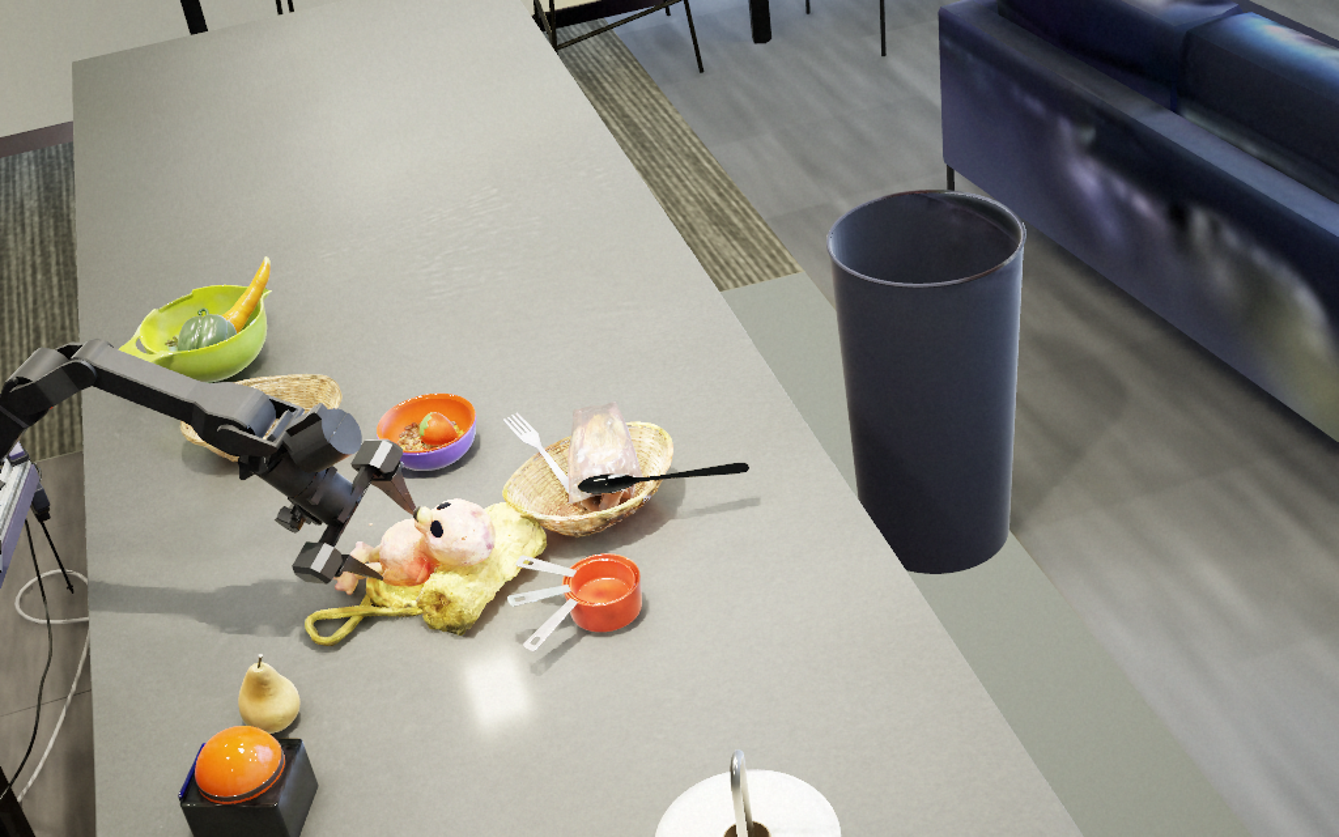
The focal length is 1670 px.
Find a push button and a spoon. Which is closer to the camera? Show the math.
Push button: at (254, 784), depth ~ 170.2 cm
Spoon: at (600, 480), depth ~ 207.3 cm
Comparison: 170.2 < 207.3
Closer to the camera: push button
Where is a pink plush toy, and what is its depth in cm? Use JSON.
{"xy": [449, 530], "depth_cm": 193.2}
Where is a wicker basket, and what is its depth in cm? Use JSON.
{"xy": [538, 487], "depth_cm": 214.5}
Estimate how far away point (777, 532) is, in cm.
206.4
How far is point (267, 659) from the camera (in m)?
1.986
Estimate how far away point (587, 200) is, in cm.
284.4
